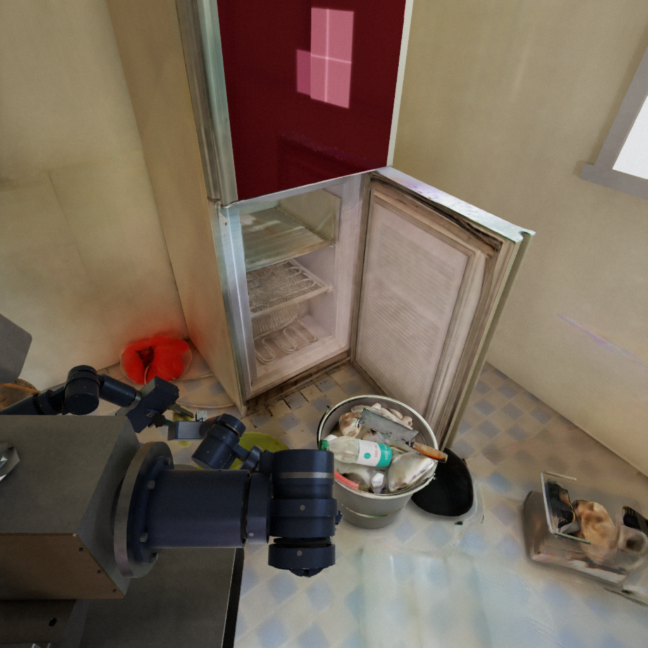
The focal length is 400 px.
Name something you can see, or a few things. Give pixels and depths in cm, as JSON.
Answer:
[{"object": "steel cleaver", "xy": [391, 427], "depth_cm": 113.5}, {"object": "clear plastic bottle", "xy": [346, 450], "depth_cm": 104.7}, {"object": "red plastic bag", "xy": [160, 359], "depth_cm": 163.6}, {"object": "clear storage box", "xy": [598, 557], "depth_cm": 104.5}, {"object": "white fridge door", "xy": [428, 362], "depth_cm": 119.0}]

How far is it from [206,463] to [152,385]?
0.357 metres

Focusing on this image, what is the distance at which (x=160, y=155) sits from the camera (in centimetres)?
118.2

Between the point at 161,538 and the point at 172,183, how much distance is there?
0.983 meters

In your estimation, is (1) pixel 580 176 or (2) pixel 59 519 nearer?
(2) pixel 59 519

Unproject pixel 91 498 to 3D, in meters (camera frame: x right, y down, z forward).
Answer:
(-0.278, 0.209, 0.479)

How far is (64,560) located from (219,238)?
76.9 cm

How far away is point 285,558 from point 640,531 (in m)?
1.074

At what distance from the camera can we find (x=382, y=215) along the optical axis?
1.162 m

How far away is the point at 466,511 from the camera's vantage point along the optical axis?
1219 mm

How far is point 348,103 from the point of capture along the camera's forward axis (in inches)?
38.74

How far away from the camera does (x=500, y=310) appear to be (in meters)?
0.998

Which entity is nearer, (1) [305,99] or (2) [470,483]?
(1) [305,99]

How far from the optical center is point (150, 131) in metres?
1.176

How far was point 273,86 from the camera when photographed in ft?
2.790

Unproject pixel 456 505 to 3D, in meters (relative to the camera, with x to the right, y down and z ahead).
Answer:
(0.400, 0.549, 1.209)

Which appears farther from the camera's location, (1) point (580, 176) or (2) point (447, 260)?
(1) point (580, 176)

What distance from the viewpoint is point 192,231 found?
1.182 metres
